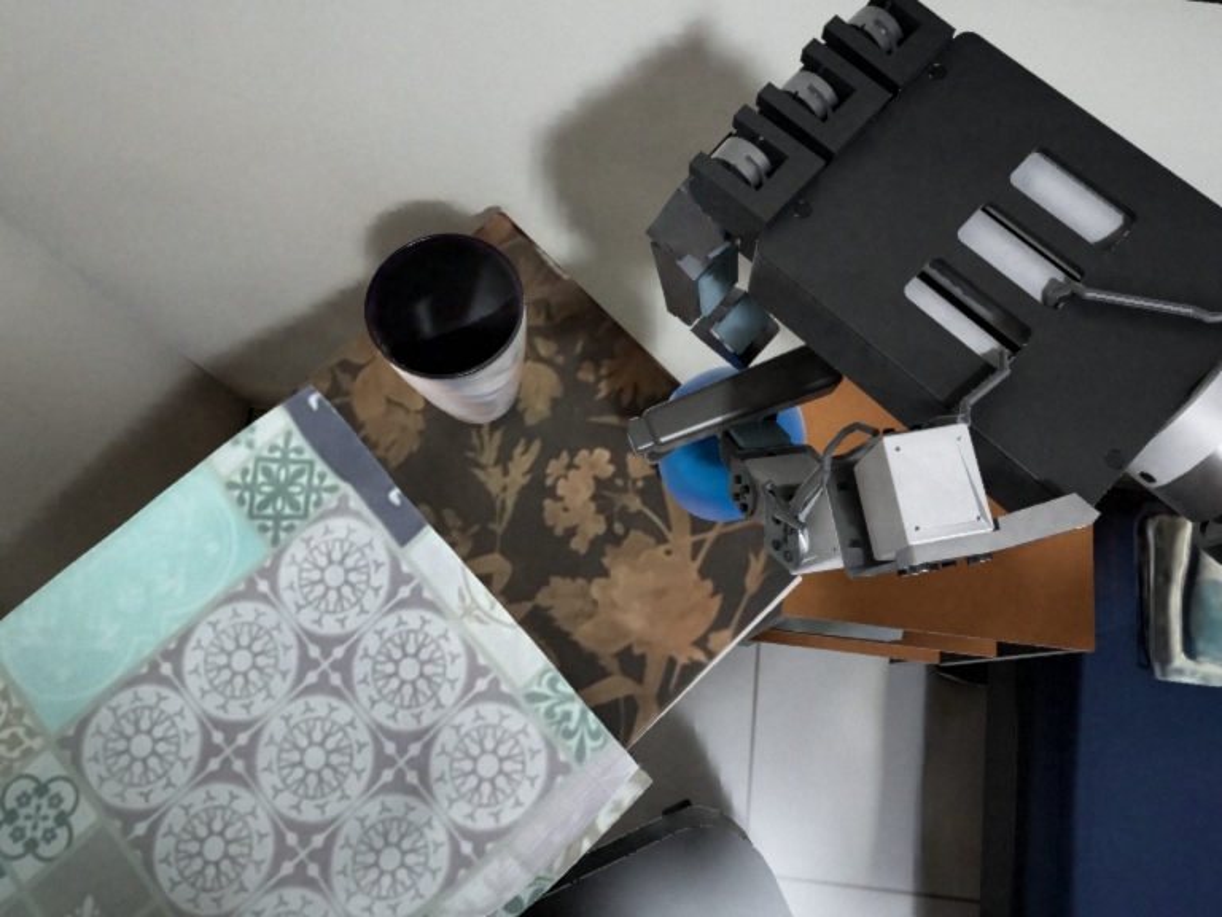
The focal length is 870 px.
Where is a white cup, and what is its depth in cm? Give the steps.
Location: (449, 323)
Edges: (445, 232), (445, 412)
Span in pixels = 412 - 232 = 180 px
Actual span ~ 11.0 cm
Depth = focal length * actual span / span in pixels = 870 * 11.0 / 180 = 53.2 cm
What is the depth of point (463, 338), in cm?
60.4
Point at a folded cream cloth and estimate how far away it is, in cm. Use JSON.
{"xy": [1178, 527], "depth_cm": 96.1}
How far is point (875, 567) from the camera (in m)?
0.26
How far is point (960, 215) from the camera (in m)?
0.26
